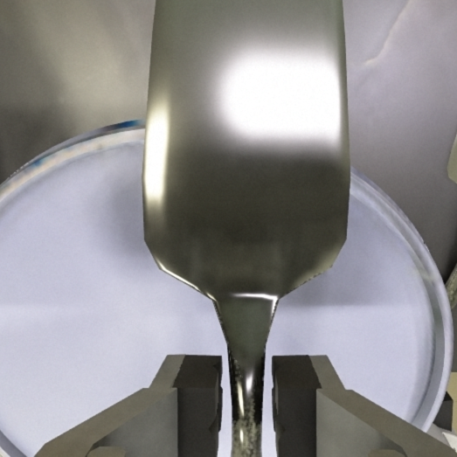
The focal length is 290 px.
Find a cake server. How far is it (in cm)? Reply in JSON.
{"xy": [274, 20], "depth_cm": 6.1}
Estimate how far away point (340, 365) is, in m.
0.15
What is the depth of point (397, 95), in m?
0.23
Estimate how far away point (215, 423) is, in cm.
6.7
